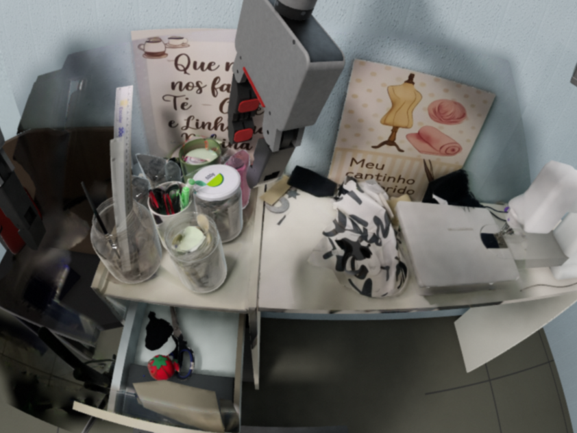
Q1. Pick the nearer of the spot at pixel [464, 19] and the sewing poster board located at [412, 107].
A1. the spot at pixel [464, 19]

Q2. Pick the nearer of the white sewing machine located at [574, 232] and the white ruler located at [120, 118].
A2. the white ruler

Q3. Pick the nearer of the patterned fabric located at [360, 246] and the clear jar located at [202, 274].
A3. the clear jar

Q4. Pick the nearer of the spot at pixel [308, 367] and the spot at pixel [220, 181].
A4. the spot at pixel [220, 181]

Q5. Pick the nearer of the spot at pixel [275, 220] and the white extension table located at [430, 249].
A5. the white extension table located at [430, 249]

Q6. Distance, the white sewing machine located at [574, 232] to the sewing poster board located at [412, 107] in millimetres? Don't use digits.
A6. four hundred ninety-eight millimetres

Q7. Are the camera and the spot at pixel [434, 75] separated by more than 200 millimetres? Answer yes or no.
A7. yes

